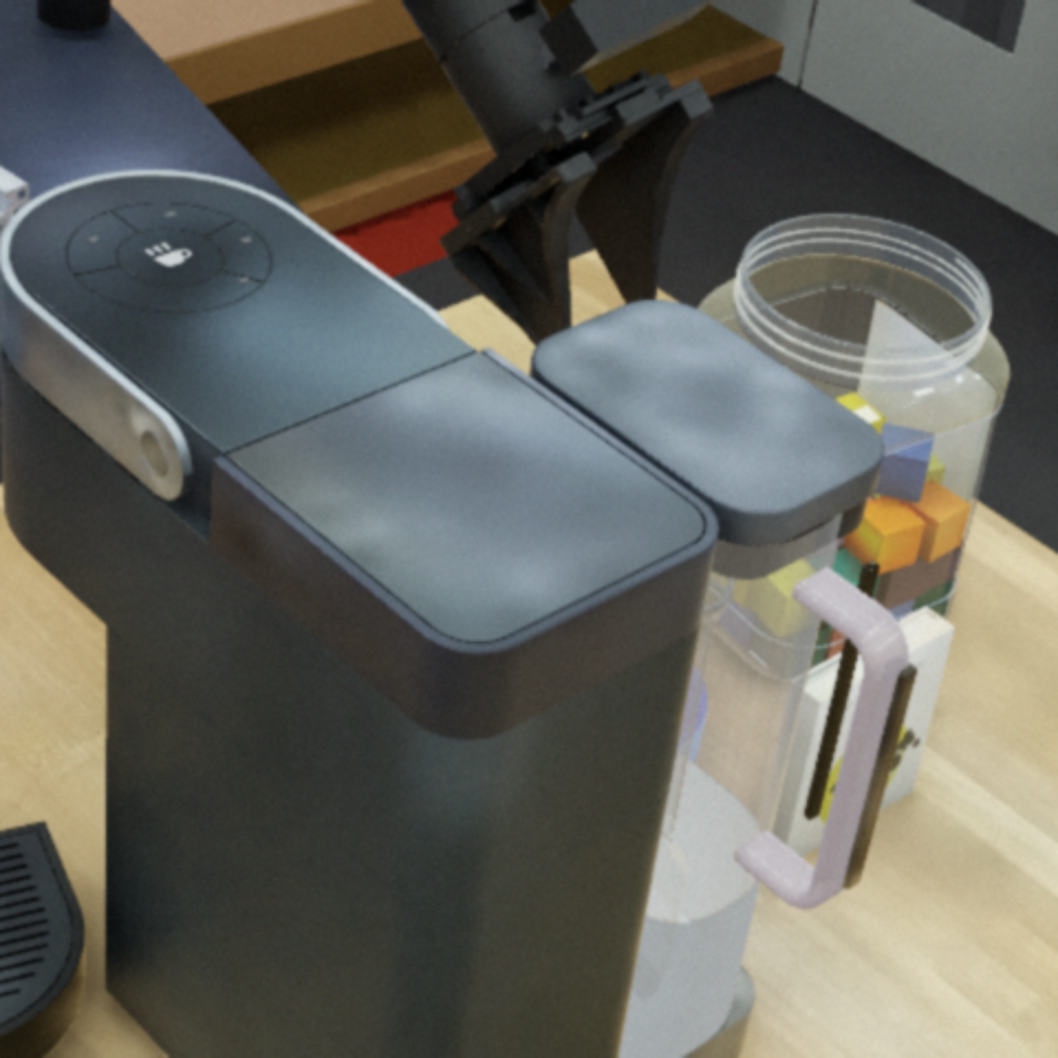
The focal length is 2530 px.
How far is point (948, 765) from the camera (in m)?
1.197
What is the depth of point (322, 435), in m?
0.830
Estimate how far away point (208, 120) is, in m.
1.587
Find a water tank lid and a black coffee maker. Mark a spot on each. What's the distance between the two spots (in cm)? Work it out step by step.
Water tank lid: at (807, 472), depth ~ 84.4 cm
Black coffee maker: at (329, 481), depth ~ 81.1 cm
Offset across the image ~ 15.7 cm
Depth offset = 84.4 - 81.1 = 3.3 cm
Distance = sqrt(offset across the image**2 + depth offset**2) = sqrt(15.7**2 + 3.3**2) = 16.0 cm
